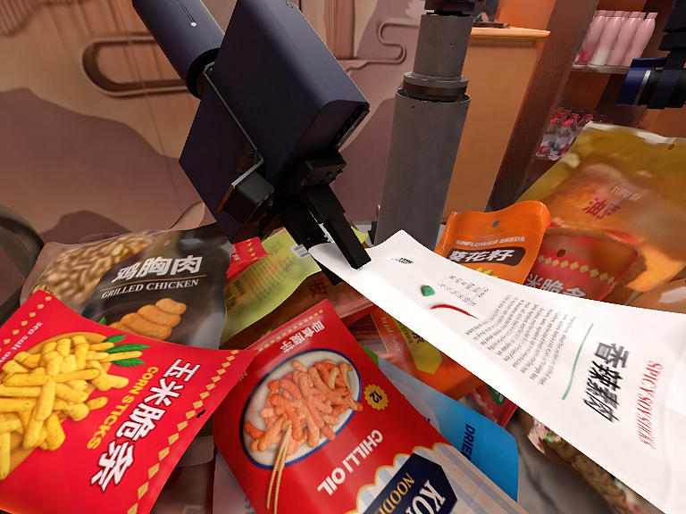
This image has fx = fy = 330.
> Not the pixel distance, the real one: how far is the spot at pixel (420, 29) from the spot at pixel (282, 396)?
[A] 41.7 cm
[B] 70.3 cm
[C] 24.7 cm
B
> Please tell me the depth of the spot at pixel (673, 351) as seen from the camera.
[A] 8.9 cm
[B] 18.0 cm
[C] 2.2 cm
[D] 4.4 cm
B
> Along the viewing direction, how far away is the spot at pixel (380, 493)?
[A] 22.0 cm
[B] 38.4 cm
A
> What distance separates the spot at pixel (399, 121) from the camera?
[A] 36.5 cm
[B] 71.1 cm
B
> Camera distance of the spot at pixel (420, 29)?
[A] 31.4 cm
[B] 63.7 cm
B
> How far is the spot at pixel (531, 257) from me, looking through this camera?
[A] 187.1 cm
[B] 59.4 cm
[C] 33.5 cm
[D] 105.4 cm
C
